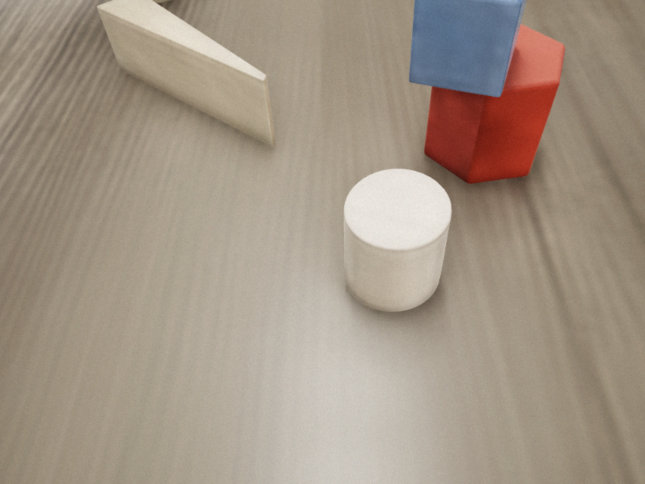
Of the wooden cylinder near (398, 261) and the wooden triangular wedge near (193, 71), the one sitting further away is the wooden triangular wedge.
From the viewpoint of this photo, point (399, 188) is 150 millimeters away.
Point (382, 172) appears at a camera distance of 154 millimeters.
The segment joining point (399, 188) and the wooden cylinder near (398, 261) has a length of 22 millimeters.
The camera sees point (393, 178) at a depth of 152 millimeters.
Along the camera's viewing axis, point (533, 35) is 178 millimeters out.
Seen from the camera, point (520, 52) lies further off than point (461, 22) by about 28 millimeters.
